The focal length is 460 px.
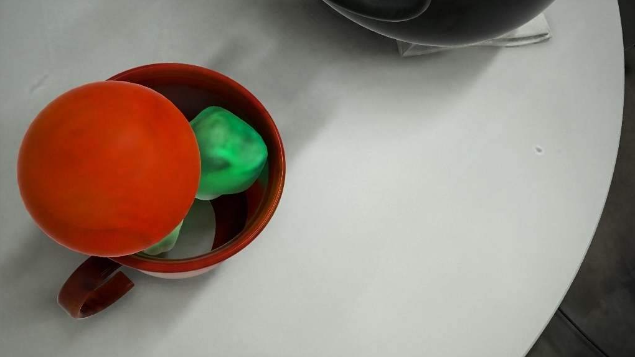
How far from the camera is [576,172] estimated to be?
1.142ft

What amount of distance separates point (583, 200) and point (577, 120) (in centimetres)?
6.7

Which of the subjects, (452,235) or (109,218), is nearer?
(109,218)

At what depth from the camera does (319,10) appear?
13.05 inches

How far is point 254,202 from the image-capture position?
240mm

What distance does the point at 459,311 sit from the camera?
0.288 meters

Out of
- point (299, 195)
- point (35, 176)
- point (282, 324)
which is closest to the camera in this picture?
point (35, 176)

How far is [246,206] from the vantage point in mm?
270

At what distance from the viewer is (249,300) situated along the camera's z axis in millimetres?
257

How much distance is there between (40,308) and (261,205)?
129 millimetres

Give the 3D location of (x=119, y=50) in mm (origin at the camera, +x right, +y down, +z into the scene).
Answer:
(-122, -79, 282)

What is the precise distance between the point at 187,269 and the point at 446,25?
0.212m

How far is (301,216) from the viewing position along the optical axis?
280 millimetres

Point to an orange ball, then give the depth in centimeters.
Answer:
(76,164), 13.7 centimeters

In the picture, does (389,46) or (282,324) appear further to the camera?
(389,46)

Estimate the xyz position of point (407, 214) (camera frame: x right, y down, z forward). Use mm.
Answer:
(59, 23, 299)

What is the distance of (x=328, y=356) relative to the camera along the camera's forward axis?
25.9cm

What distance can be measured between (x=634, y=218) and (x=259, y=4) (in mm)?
1412
